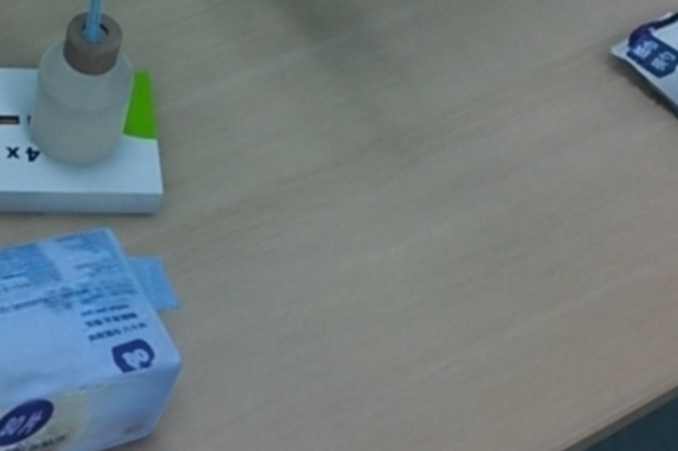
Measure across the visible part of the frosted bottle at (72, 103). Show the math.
Actual size ~ 6.4 cm
Opposite edges: (33, 96), (125, 113)
Apparent size = sqrt((125 - 33)**2 + (113 - 96)**2) = 94 px
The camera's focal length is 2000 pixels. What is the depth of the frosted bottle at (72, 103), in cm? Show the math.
Distance = focal length * actual size / apparent size = 2000 * 6.4 / 94 = 136.2 cm
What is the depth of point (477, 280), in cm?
140.7
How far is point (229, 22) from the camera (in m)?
1.53
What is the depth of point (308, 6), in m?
1.55
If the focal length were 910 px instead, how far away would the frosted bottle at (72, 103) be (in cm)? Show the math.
Distance = focal length * actual size / apparent size = 910 * 6.4 / 94 = 62.0 cm
